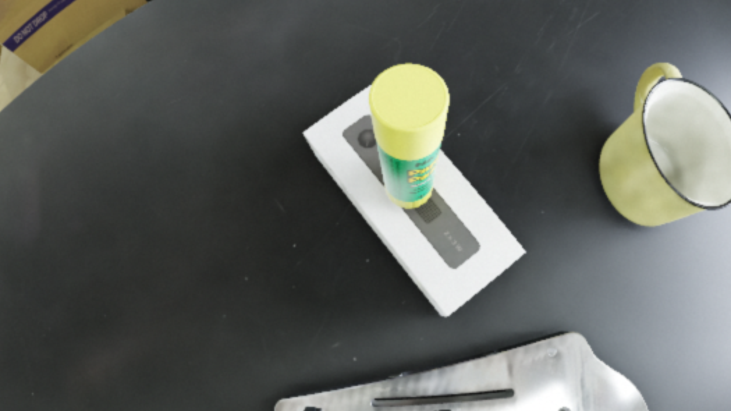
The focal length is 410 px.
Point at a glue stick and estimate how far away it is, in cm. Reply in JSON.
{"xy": [407, 192], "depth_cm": 22.0}
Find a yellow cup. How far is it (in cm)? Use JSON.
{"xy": [694, 153], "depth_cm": 26.6}
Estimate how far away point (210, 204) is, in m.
0.307
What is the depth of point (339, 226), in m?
0.300
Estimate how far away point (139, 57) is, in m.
0.337
